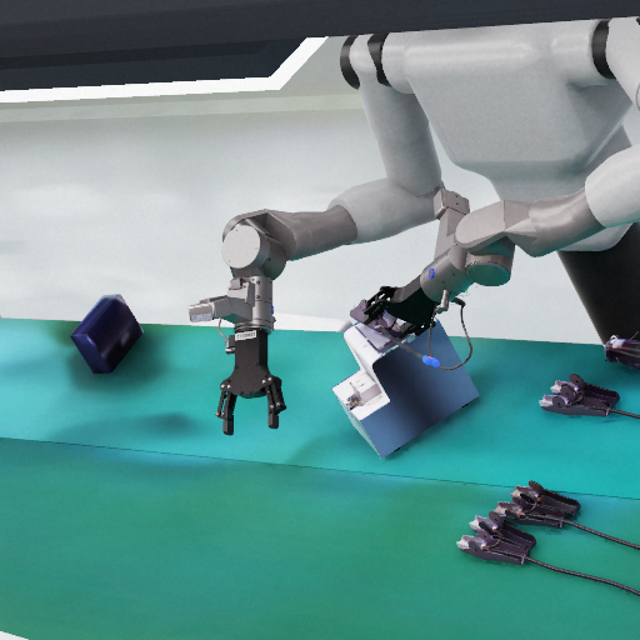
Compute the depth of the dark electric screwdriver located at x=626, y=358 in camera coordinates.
Around 3.58 m.

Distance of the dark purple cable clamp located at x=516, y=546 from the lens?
3.38 m, roughly.

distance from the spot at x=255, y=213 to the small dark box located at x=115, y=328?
About 0.56 m.

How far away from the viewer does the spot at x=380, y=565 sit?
3.51 m from the camera.

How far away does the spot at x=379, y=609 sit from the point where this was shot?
The spot at x=379, y=609 sits about 3.43 m away.

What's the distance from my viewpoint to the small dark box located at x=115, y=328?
Somewhere near 4.30 m.

